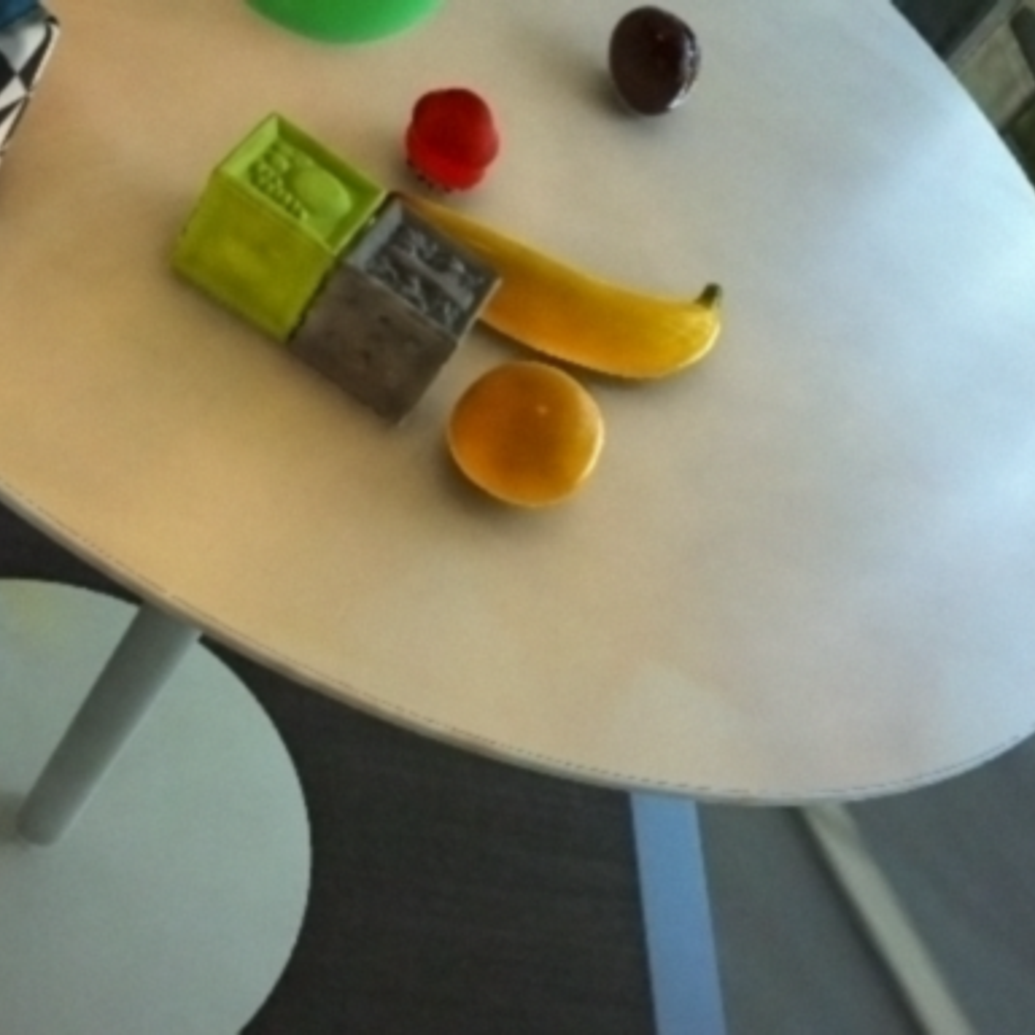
Operator: What does the orange fruit @ (491, 424) measure across? Measure in cm.
Robot: About 5.8 cm
Operator: What does the grey block @ (443, 287) measure across? Measure in cm.
Robot: About 5.4 cm
Operator: What does the small red fruit @ (440, 149) measure across? Measure in cm.
Robot: About 4.4 cm
Operator: Which lies at a shorter distance from the camera: the dark plum @ (661, 63) or the lime block @ (292, 208)?
Robot: The lime block
Operator: Order the grey block @ (443, 287) and the small red fruit @ (440, 149) by distance to the camera: which is closest?
Robot: The grey block
